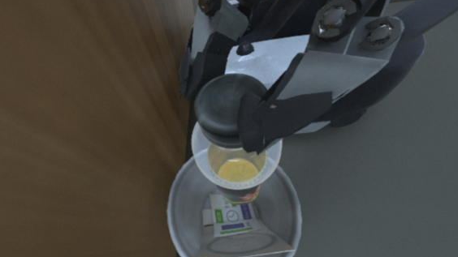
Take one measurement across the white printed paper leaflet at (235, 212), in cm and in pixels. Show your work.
Actual span ≈ 13.9 cm
Edge pixels: (212, 215), (254, 211)
Span in pixels = √((254 − 212)² + (215 − 211)²) = 42 px
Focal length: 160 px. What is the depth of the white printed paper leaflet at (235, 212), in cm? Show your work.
Distance = focal length × actual span ÷ span in pixels = 160 × 13.9 ÷ 42 = 53.0 cm
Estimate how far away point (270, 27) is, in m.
0.60
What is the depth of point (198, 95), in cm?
8.9
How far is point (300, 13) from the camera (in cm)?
47.2
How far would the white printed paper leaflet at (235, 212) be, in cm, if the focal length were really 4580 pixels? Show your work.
Distance = focal length × actual span ÷ span in pixels = 4580 × 13.9 ÷ 42 = 1515.8 cm
